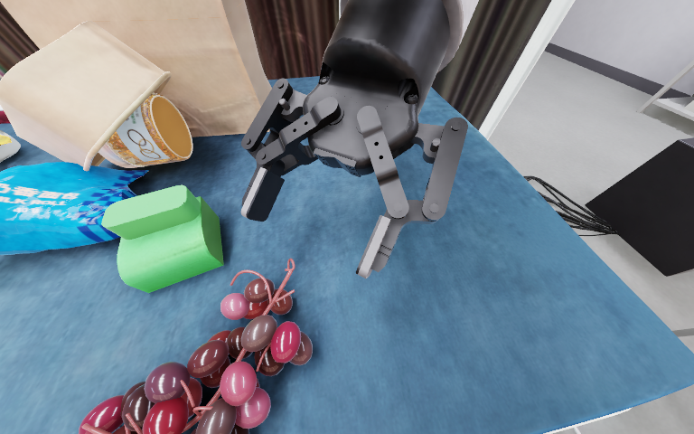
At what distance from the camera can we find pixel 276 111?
0.497ft

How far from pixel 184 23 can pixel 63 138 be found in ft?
0.52

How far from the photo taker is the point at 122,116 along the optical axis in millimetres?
175

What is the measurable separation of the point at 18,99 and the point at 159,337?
0.20 metres

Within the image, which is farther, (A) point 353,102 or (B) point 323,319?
(B) point 323,319

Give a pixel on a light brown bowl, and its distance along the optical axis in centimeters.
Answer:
(114, 80), 17.5 centimeters

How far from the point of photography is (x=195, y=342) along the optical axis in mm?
157

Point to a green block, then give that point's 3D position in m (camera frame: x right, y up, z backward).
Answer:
(168, 221), at (-0.151, -0.004, -0.173)

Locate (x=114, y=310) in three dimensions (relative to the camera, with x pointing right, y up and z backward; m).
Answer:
(-0.195, -0.078, -0.171)

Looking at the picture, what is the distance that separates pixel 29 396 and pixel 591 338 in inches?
15.97

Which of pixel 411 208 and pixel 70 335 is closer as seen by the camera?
pixel 411 208

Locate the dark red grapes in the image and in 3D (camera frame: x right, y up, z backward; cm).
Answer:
[244, 397], at (-5.5, -9.7, -11.0)

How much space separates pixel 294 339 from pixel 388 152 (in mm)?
125

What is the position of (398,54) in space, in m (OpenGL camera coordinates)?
(0.028, 0.086, -0.108)

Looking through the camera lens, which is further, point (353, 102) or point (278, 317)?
point (278, 317)

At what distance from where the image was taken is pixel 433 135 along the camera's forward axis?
124 mm

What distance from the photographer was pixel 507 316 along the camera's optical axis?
0.17 metres

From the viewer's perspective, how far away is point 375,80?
0.13 m

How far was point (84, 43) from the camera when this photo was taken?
166 millimetres

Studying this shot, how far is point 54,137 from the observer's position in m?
0.17
